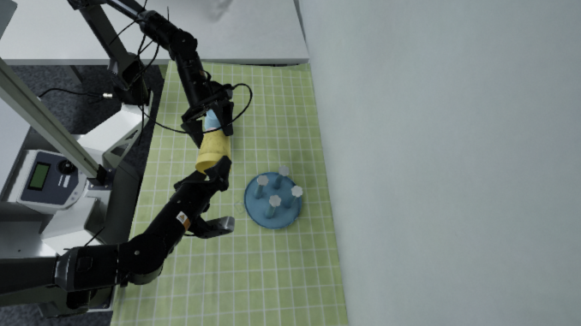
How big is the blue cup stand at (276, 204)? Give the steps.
True size ≈ 18.3 cm
Endpoints: (257, 175), (290, 224)
Size in pixels = √((290 - 257)² + (224 - 175)²) = 59 px
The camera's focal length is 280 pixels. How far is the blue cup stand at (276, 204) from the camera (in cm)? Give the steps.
Distance from the camera = focal length × true size / size in pixels = 280 × 18.3 / 59 = 86.8 cm
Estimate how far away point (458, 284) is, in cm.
40.5
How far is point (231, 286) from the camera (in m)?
0.755
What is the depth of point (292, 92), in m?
1.108
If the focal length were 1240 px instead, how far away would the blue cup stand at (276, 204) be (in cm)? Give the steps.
Distance from the camera = focal length × true size / size in pixels = 1240 × 18.3 / 59 = 384.6 cm
